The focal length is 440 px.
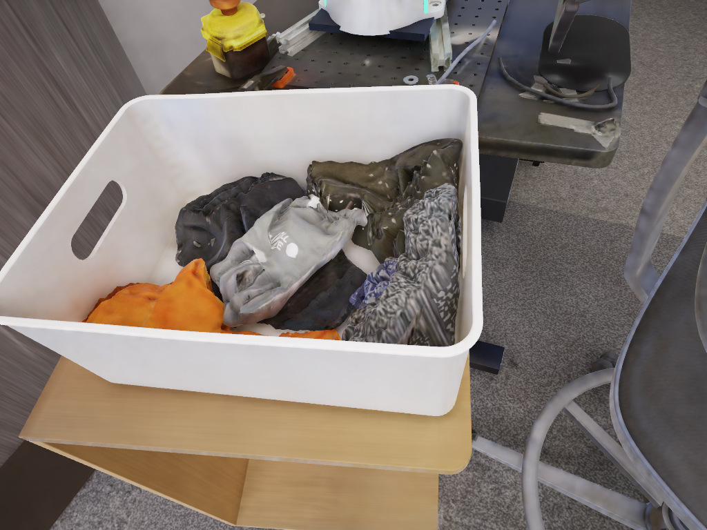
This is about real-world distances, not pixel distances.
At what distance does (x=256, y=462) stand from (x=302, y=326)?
69.8 centimetres

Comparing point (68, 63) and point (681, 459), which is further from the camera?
point (68, 63)

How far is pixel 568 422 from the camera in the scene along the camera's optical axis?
1041 millimetres

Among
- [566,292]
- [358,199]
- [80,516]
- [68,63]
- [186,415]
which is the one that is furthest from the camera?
[566,292]

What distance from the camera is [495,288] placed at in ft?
4.191

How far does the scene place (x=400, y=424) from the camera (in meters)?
0.402

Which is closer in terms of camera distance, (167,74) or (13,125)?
(13,125)

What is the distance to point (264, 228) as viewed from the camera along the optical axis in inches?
19.16

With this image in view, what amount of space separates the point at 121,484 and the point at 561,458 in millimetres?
1028

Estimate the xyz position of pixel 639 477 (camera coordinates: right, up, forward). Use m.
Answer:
(0.483, -0.360, 0.745)

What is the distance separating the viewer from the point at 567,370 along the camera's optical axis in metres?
1.114

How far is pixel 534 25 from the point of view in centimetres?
64.3

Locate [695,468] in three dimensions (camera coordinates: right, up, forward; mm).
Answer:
(242, -144, 312)

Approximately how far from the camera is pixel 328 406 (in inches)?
16.54

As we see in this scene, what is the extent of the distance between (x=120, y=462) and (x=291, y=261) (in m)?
0.372

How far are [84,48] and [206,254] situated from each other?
19.58 inches

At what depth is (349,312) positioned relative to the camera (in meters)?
0.464

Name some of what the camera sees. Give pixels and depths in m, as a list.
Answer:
- grey chair [647,397]: 0.345 m
- emergency stop button [237,52]: 0.615 m
- white basket [155,134]: 0.529 m
- black stand [589,52]: 0.581 m
- clamp [270,76]: 0.574 m
- light grey cloth [271,282]: 0.462 m
